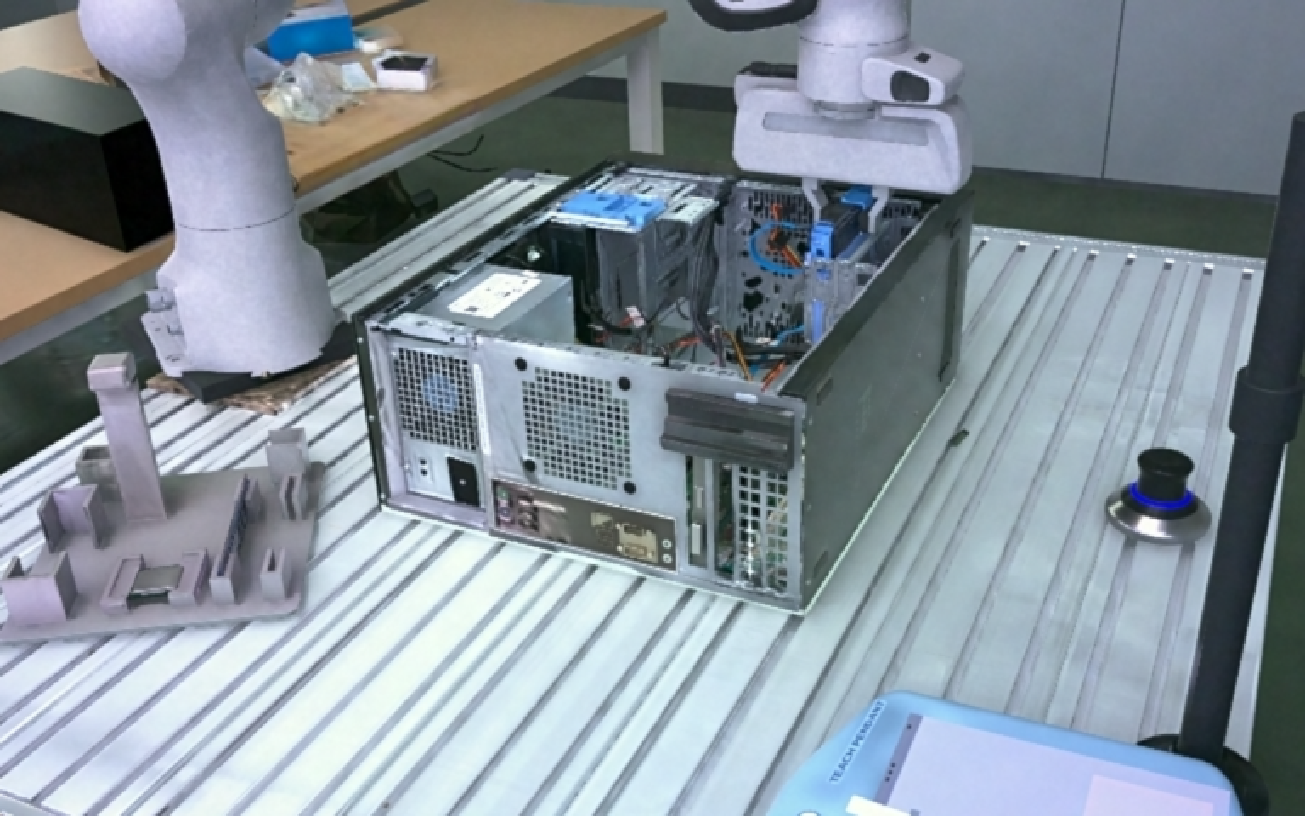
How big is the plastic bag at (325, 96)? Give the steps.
True size ≈ 14.6 cm
Opposite edges: (275, 79), (353, 106)
Size in pixels = √((353 − 275)² + (106 − 79)²) = 83 px
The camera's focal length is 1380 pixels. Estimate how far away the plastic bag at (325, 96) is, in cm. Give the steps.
Depth = focal length × true size ÷ size in pixels = 1380 × 14.6 ÷ 83 = 242.7 cm
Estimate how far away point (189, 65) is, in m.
1.122
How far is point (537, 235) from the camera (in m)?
1.248
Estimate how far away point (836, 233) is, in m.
1.131
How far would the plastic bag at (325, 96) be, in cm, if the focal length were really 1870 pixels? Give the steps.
Depth = focal length × true size ÷ size in pixels = 1870 × 14.6 ÷ 83 = 328.9 cm
